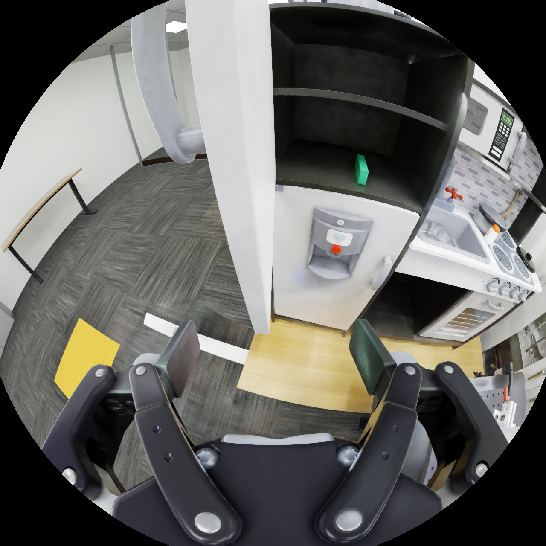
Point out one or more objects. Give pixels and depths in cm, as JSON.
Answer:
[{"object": "green block", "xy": [362, 177], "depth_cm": 29.2}, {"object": "oven door", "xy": [461, 327], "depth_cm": 51.0}]

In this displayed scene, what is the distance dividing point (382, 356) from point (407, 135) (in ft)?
1.63

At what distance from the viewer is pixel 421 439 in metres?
0.19

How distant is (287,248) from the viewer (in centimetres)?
44.1

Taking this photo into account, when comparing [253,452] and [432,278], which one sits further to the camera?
[432,278]

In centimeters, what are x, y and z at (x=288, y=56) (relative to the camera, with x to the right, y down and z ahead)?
(3.4, -46.6, 24.9)

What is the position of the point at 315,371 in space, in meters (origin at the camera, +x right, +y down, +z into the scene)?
(0.157, 0.363, 0.671)

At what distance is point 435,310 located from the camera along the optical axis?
53.2cm

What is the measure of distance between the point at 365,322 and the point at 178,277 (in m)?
1.38

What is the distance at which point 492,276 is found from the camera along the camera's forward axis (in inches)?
11.62

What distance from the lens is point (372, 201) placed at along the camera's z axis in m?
0.29

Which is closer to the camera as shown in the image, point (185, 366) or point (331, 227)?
point (185, 366)

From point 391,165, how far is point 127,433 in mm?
1601

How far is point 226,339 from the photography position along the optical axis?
101.9 cm

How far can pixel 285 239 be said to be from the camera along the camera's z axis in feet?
1.39

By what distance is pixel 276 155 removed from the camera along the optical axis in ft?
1.15

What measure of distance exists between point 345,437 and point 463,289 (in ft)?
2.64

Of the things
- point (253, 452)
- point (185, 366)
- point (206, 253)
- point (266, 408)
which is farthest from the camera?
point (206, 253)
